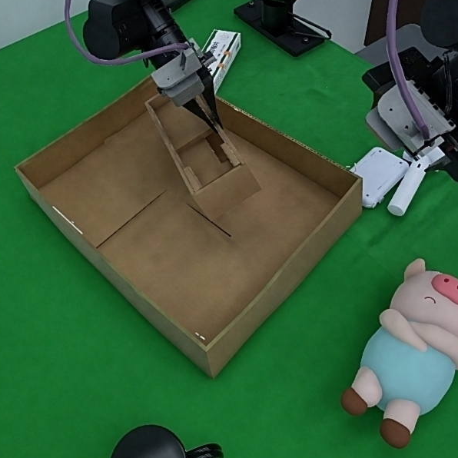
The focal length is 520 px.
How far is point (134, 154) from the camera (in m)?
0.919
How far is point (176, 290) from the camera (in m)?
0.740
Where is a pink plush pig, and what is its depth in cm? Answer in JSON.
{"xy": [424, 312], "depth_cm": 59.8}
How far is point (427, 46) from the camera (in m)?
1.380
